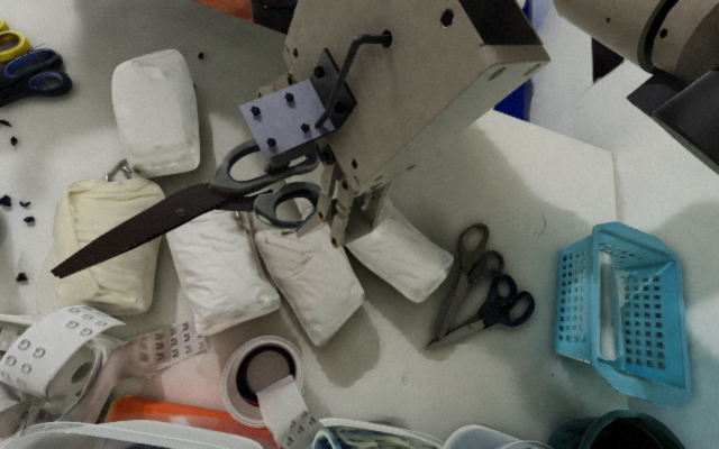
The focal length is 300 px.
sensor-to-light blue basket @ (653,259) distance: 48.6 centimeters
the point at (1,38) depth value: 42.3 centimeters
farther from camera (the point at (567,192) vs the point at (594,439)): the point at (567,192)
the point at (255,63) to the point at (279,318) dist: 42.0 centimeters
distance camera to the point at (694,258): 45.9 centimeters
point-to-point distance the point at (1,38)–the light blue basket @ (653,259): 103.3 centimeters
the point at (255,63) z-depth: 51.0 centimeters
